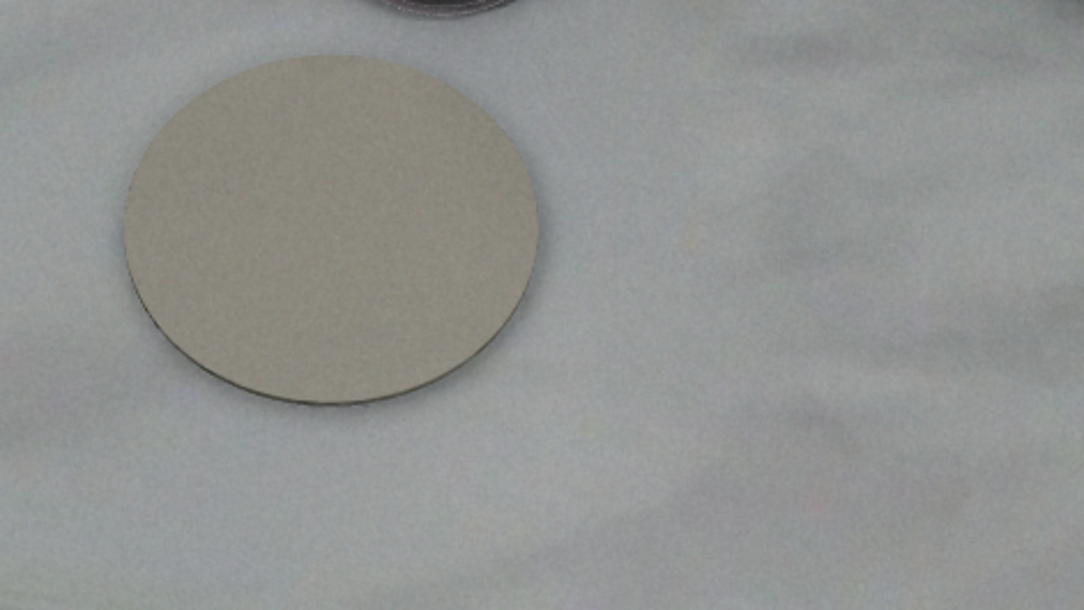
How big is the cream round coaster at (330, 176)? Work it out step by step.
Physical span: about 12.5 cm
Edge pixels: (124, 231), (538, 231)
Span in pixels = 538 - 124 = 414 px
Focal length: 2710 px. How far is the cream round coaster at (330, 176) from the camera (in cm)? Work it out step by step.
Depth = focal length * physical span / span in pixels = 2710 * 12.5 / 414 = 81.8 cm
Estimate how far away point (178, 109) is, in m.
0.847
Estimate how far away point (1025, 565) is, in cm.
77.6
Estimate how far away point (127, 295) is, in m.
0.811
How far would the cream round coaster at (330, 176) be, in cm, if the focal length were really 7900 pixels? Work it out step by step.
Depth = focal length * physical span / span in pixels = 7900 * 12.5 / 414 = 238.5 cm
